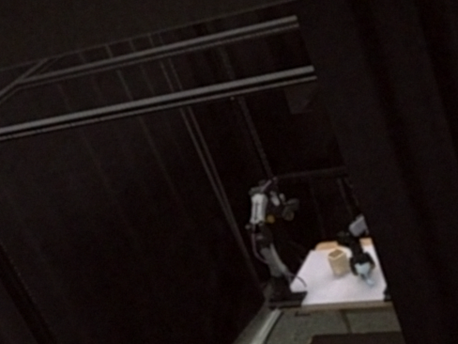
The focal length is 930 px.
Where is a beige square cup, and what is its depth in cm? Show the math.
Location: (337, 258)
Opposite edges: (334, 249), (343, 274)
Apparent span = sqrt((343 - 334)**2 + (274 - 249)**2) = 27 px
Actual span ~ 13.7 cm
Distance from the camera = focal length * actual span / apparent span = 930 * 13.7 / 27 = 471.9 cm
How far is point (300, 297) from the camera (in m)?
4.595
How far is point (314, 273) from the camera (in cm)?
479.1
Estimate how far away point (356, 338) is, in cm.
458.6
